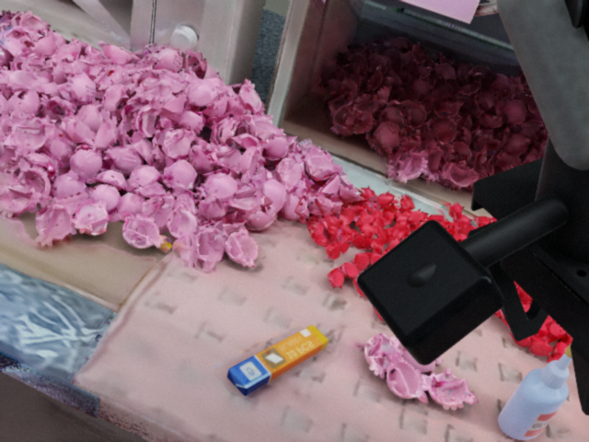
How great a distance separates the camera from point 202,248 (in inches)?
21.27

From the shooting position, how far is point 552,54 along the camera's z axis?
0.777 feet

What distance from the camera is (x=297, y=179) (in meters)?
0.607

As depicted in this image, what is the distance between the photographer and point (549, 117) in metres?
0.250

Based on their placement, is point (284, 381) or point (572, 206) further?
point (284, 381)

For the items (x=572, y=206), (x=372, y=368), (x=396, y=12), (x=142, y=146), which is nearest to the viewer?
(x=572, y=206)

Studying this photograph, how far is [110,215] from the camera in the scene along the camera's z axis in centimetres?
55.9

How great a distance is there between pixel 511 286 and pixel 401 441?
6.62 inches

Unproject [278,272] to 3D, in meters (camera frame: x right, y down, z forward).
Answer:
(-0.013, 0.042, 0.558)

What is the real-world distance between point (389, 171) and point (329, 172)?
0.319 ft

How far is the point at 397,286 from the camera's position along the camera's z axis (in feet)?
0.865

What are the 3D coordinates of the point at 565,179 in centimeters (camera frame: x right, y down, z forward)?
(10.5, -1.6, 26.3)

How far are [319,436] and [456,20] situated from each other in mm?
581

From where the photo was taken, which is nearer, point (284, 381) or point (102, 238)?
point (284, 381)

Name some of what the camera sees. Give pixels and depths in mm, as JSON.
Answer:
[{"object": "glue bottle", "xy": [545, 402], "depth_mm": 451}, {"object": "pink half shell", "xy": [92, 223], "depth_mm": 534}]

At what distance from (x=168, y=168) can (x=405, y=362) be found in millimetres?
252

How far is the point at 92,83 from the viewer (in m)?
0.598

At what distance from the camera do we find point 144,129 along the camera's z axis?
587 mm
